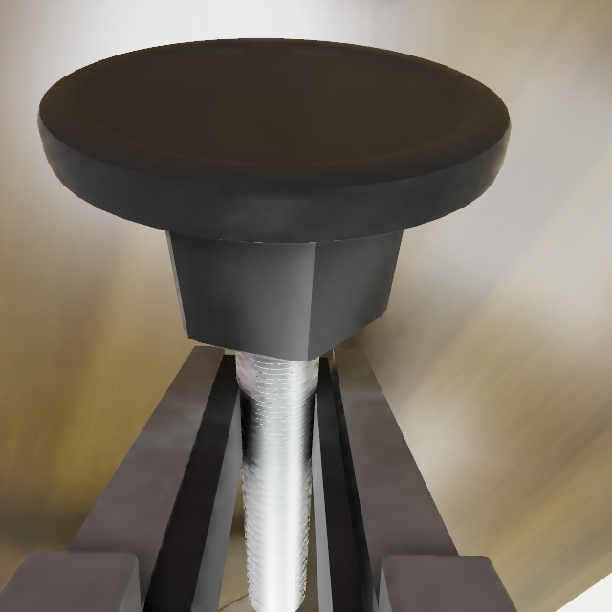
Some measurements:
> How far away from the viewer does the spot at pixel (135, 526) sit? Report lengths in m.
approx. 0.044 metres
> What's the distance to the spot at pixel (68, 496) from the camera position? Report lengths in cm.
approx. 32.2 centimetres
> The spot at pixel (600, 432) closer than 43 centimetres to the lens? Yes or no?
yes
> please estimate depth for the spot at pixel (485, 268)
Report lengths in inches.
approx. 9.3 inches
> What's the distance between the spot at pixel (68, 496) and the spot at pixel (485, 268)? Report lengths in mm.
approx. 248 millimetres
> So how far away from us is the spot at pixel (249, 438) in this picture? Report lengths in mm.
approx. 73 millimetres
